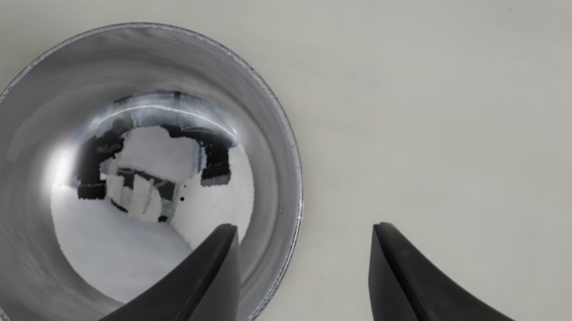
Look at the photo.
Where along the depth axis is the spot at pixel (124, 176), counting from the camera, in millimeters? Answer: 217
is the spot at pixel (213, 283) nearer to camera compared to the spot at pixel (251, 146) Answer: Yes.
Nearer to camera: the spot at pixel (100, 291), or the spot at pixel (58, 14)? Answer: spot at pixel (100, 291)
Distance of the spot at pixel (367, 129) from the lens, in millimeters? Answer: 217
